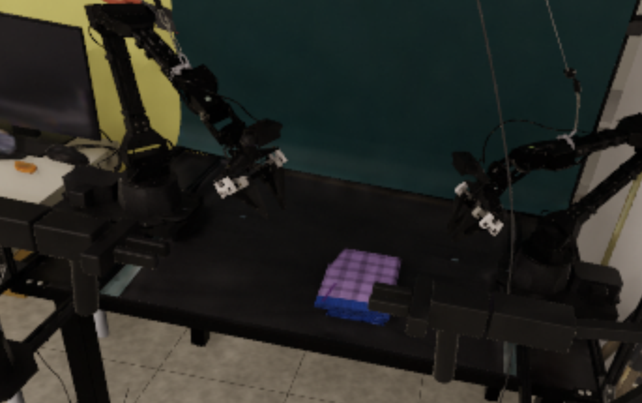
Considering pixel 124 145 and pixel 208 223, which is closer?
pixel 124 145

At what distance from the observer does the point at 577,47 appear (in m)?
1.451

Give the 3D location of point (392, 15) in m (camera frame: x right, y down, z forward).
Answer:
(0.194, -0.474, 1.552)

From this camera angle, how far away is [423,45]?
156.2 centimetres

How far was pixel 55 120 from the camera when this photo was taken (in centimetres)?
180.2

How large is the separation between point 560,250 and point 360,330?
0.482 metres

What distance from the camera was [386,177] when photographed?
1.727 m

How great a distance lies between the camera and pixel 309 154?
177.9cm

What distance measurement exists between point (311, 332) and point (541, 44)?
94.4cm

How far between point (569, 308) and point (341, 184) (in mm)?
1097

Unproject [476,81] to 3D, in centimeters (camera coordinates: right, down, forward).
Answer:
(42.5, -32.3, 156.2)

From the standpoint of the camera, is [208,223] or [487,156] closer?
[208,223]

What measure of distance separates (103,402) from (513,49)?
1.374 metres

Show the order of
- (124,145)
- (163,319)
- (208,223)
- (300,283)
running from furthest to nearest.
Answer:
(208,223) > (124,145) > (300,283) > (163,319)

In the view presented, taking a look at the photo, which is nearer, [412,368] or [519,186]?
[412,368]

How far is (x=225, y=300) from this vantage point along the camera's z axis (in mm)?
1244

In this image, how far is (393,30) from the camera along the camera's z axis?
156.7 cm

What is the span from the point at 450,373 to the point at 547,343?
145mm

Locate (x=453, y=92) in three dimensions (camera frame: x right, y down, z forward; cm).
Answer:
(37.1, -29.7, 159.4)

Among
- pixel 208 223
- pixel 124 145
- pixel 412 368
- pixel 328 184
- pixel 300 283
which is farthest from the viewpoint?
pixel 328 184

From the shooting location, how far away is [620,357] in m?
0.962

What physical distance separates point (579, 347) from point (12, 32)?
1603 millimetres

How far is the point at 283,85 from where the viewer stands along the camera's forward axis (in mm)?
1726
